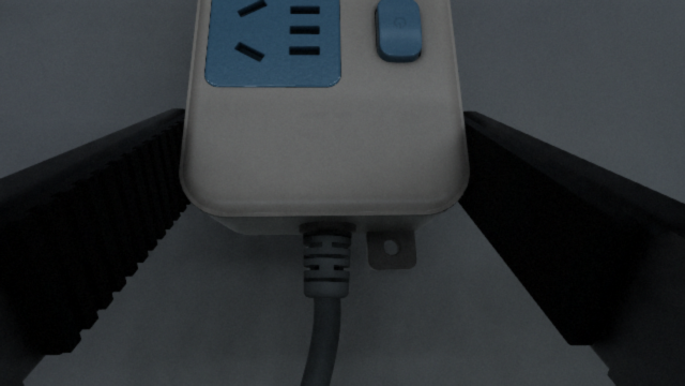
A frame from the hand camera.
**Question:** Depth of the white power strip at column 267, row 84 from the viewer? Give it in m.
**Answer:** 0.09m.

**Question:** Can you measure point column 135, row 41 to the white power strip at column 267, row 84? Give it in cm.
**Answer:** roughly 15cm

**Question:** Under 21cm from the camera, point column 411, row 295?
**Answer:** yes

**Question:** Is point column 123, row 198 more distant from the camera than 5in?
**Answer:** no

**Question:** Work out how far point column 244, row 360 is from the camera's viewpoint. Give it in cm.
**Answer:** The depth is 14cm.

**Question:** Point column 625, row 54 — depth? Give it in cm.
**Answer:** Its depth is about 24cm.

